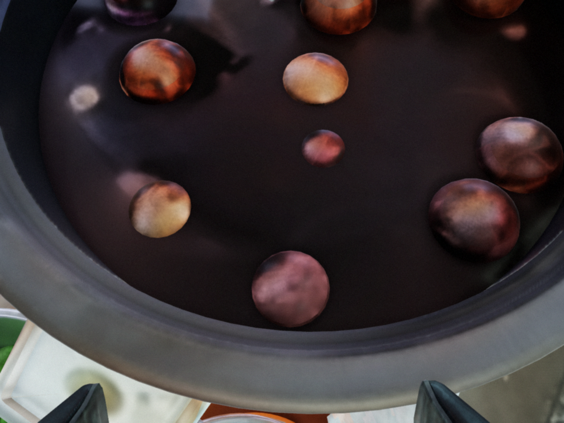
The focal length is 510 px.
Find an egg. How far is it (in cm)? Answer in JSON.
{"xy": [330, 80], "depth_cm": 28.8}
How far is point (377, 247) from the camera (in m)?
0.26
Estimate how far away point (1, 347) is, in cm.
38.8
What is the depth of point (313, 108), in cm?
29.0
